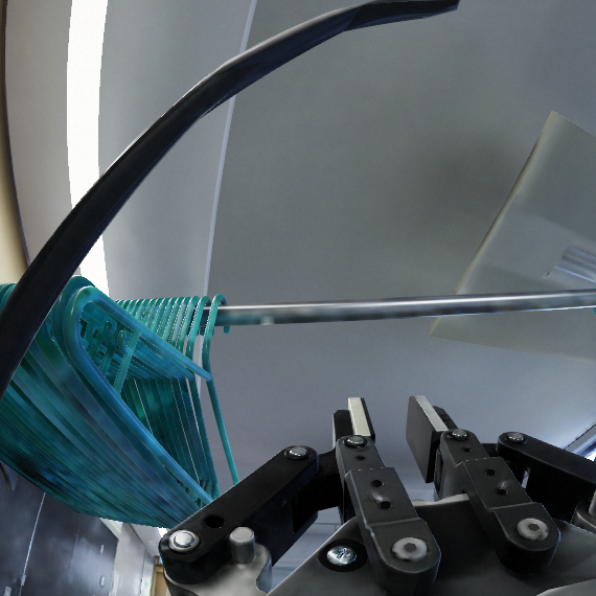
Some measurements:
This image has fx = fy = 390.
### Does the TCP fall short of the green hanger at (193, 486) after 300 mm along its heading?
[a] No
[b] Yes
a

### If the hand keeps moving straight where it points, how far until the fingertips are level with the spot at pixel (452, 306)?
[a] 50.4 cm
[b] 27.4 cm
b

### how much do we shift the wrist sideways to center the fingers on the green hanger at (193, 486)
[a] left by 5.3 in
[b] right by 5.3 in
a

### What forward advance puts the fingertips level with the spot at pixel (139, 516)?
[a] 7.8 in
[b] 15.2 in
a

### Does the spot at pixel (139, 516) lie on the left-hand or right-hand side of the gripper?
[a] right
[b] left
b

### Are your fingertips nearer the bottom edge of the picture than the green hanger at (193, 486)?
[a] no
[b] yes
a

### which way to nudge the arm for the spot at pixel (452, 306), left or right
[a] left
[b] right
b

